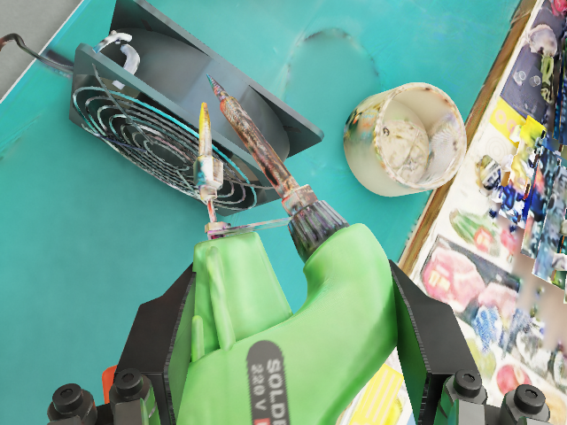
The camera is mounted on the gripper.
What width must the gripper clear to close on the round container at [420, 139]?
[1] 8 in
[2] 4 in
[2]
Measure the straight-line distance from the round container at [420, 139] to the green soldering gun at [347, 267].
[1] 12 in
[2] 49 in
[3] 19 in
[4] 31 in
[1]
